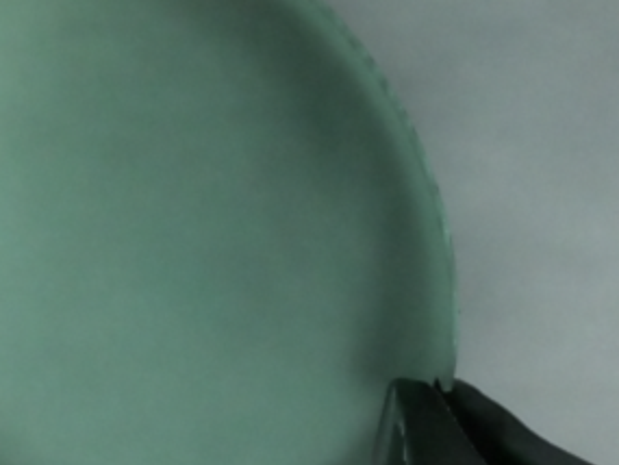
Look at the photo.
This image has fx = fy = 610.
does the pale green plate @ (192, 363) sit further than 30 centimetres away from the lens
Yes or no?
No.

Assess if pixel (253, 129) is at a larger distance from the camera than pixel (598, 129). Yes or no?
No.

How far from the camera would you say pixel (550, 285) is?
Roughly 17.1 centimetres.

